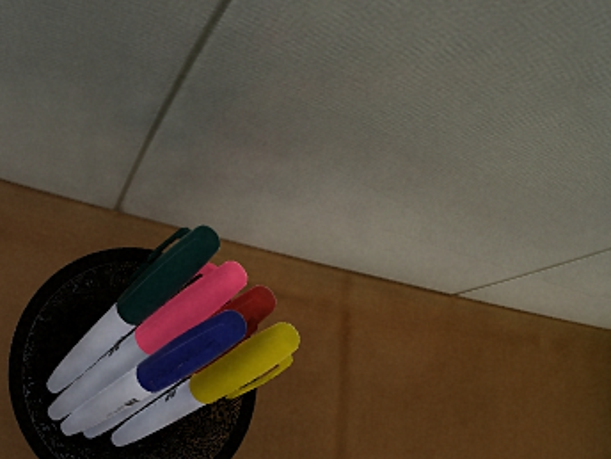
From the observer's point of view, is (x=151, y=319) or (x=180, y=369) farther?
(x=151, y=319)

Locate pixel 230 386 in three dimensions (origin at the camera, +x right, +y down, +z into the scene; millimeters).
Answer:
(-28, 56, 179)

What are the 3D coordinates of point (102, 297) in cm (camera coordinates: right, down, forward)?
(-10.4, 3.4, 24.9)

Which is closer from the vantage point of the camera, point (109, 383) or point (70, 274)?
point (70, 274)

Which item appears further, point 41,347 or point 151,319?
point 41,347

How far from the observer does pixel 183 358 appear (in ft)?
0.55

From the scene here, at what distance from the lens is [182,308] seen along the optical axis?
0.18 meters

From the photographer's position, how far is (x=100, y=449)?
9.30 inches

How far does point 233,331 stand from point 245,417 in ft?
0.14

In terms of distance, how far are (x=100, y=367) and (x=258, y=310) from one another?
3.30 inches

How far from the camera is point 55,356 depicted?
0.24 m

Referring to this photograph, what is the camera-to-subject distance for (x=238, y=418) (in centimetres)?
18.0

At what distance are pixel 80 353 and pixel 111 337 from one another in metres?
0.02

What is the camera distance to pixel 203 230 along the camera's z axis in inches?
6.52

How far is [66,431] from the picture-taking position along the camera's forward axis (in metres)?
0.22

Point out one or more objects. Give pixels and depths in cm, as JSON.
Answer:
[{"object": "yellow marker", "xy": [155, 413], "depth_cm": 20.6}, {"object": "green marker", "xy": [116, 330], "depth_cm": 19.1}, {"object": "blue marker", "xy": [118, 390], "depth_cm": 19.1}, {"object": "blue cap", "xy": [176, 365], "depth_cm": 16.9}, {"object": "yellow cap", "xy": [230, 370], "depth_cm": 17.4}, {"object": "green cap", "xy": [185, 257], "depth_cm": 16.6}]

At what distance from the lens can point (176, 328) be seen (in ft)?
0.60

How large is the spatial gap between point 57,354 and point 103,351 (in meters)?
0.06
